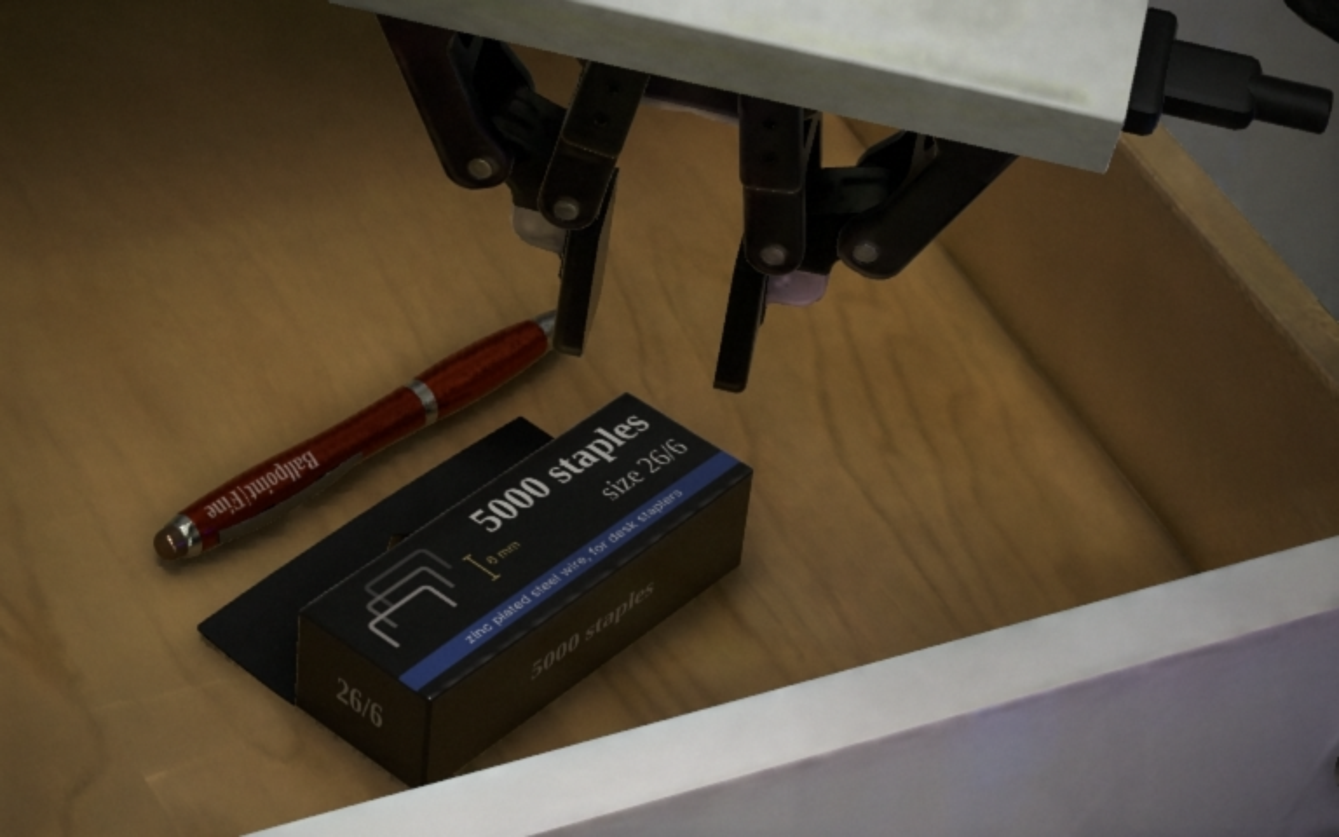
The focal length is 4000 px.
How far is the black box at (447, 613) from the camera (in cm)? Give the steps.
True size ~ 11.4 cm
Edges: (306, 713), (700, 437)
Size in the image = sqrt((700 - 306)**2 + (713 - 437)**2) = 481 px
Distance from the camera = focal length * true size / size in the image = 4000 * 11.4 / 481 = 94.8 cm
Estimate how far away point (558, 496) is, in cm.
90.7
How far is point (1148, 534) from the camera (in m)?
0.963
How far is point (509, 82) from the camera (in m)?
0.807
